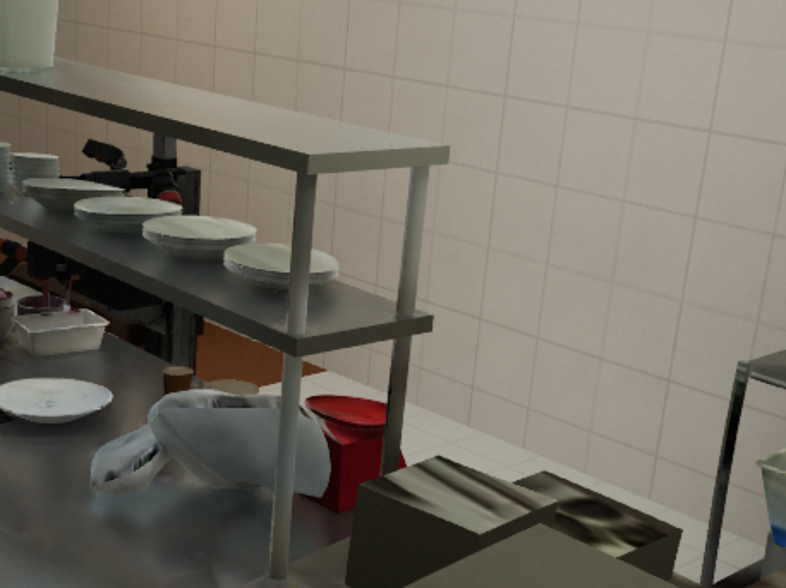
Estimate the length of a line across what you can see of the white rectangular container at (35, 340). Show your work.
Real size ≈ 22.1 cm
Opposite edges: (17, 337), (104, 328)
Size in pixels = √((104 - 17)² + (337 - 328)²) = 87 px
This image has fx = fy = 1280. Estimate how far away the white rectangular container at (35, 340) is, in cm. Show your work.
Distance = focal length × real size / size in pixels = 1280 × 22.1 / 87 = 325.1 cm
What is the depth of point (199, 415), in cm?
243.6
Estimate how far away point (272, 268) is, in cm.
218.5
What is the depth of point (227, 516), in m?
2.425
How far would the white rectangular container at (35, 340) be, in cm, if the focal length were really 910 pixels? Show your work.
Distance = focal length × real size / size in pixels = 910 × 22.1 / 87 = 231.2 cm
